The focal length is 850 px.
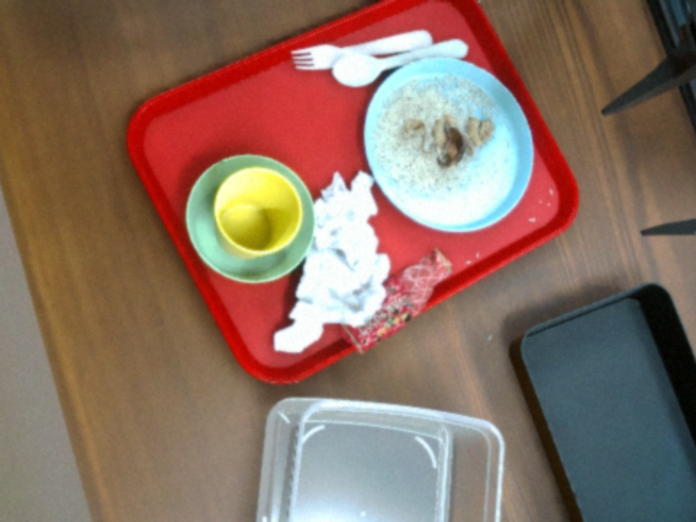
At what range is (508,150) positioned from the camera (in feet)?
2.984

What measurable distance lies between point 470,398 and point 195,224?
324 mm

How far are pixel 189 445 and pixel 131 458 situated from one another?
5.2 cm

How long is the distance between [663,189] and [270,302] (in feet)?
1.550

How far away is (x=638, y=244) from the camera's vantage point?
94.3 cm

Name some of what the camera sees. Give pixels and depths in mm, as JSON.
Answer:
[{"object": "red snack wrapper", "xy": [412, 300], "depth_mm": 832}, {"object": "black bin", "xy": [654, 396], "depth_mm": 911}, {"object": "yellow cup", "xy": [266, 206], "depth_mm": 806}, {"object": "white crumpled napkin", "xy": [345, 234], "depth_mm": 810}, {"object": "light blue plate", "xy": [519, 171], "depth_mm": 901}]

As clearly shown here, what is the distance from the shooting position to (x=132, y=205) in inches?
31.33

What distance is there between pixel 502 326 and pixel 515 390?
0.217 feet

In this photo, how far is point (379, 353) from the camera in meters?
0.838

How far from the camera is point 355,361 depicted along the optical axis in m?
0.830

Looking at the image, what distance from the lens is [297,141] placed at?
84.8 cm

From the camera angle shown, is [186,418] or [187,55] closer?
[186,418]

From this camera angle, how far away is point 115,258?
783 mm

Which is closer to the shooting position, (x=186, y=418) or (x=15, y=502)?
(x=15, y=502)

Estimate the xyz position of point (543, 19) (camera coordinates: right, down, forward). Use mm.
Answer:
(220, -272, 961)

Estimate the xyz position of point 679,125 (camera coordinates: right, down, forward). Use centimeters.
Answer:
(38.2, -15.6, 98.7)

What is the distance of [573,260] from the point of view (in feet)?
3.008

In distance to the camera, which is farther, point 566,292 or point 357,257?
point 566,292
